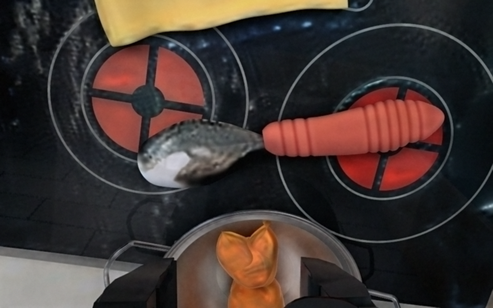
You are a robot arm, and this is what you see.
Operator: If I want the jaws centered on the spot at pixel (x=203, y=61) vertically in the wrist view, how far up or down do I go, in inches?
Robot: Up: 3.5 in.
Operator: what's the side-to-side gap from the fingers to the spot at pixel (x=203, y=61)
Report lengths in inches.
Robot: Left: 0.6 in.
Operator: how far do I still have to push forward to be even with the orange toy at (x=256, y=257)
Report lengths in inches.
Robot: 1.8 in.
